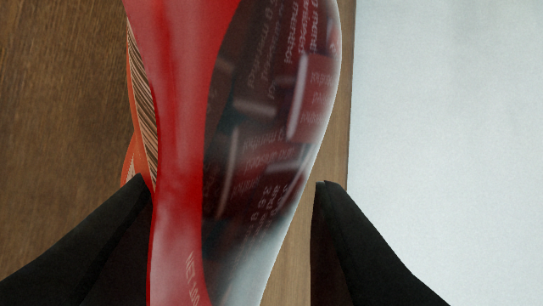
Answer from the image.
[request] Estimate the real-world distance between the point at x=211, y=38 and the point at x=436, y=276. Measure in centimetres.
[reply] I get 47.9 centimeters.
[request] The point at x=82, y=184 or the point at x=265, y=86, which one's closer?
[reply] It's the point at x=265, y=86.
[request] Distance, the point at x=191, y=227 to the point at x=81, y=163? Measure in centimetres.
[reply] Around 24.3 centimeters, point to point.
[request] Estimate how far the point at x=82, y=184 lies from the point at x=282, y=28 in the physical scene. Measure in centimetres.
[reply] Best guess: 24.0 centimeters.
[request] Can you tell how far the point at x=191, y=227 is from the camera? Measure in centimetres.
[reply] That's 7.1 centimeters.
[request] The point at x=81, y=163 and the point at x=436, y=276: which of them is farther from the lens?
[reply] Probably the point at x=436, y=276.
